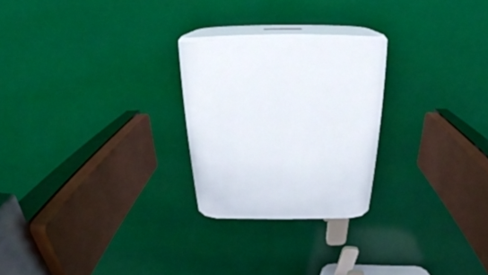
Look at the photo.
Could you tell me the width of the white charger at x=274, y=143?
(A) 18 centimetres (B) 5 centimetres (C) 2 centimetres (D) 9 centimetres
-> B
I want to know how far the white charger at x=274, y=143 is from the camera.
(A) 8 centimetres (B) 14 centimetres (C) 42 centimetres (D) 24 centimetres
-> A
